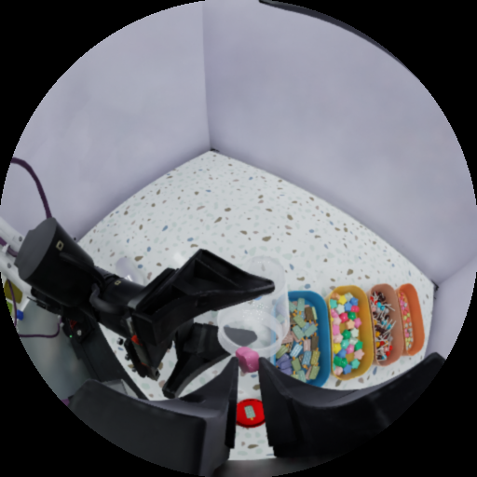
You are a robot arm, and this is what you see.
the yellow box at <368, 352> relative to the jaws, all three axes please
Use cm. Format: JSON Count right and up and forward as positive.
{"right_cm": 24.9, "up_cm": -16.1, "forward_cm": 5.5}

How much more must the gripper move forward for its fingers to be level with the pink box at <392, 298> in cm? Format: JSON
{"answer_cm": 13.2}

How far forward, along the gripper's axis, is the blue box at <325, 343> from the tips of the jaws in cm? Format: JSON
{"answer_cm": 9.1}

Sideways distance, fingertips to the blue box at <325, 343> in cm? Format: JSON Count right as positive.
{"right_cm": 14.7}

